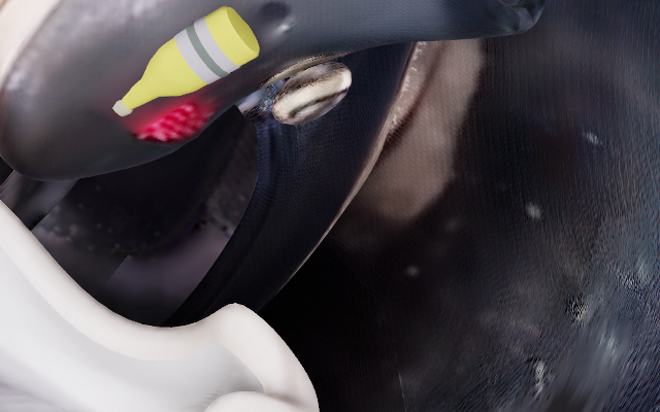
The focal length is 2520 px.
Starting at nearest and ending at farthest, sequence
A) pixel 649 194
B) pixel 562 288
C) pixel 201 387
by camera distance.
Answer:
pixel 201 387 → pixel 649 194 → pixel 562 288

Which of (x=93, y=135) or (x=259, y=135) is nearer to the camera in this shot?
(x=93, y=135)

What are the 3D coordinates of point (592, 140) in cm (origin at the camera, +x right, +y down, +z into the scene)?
(7.0, -1.7, 66.9)

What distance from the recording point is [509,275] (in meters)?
0.72

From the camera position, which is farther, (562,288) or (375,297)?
(375,297)

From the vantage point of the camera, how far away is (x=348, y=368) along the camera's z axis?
71.9 cm

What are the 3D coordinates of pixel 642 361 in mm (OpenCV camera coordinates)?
(72, 36, 577)

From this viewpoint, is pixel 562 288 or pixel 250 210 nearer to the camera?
pixel 250 210

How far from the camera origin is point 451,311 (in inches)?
28.81

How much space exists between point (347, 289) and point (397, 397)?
0.04m

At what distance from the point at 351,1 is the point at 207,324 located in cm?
7.9

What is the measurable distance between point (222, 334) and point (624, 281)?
0.14m

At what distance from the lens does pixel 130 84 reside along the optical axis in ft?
1.83

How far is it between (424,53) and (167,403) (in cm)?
22.3

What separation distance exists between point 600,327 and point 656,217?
1.54 inches

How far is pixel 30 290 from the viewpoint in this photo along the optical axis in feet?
1.79

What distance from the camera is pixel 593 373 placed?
618mm

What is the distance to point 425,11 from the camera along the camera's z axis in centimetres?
55.3

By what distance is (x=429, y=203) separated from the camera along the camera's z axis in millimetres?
745

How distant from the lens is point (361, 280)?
0.74 metres

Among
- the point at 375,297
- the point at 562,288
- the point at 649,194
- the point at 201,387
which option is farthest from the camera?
the point at 375,297

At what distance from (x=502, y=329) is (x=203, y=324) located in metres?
0.20

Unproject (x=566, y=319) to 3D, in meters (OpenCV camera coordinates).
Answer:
(0.063, 0.030, 0.666)
